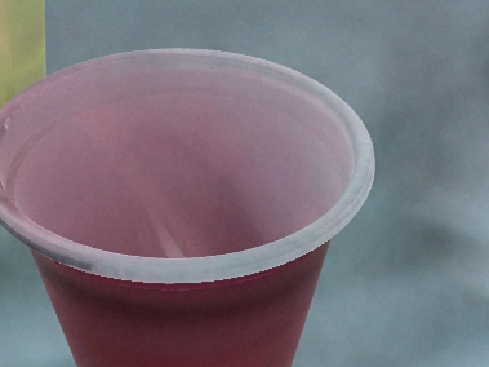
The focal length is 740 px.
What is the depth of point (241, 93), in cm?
17.0
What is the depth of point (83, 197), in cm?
17.1
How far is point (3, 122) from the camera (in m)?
0.14
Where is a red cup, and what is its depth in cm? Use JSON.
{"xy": [139, 238], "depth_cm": 18.9}
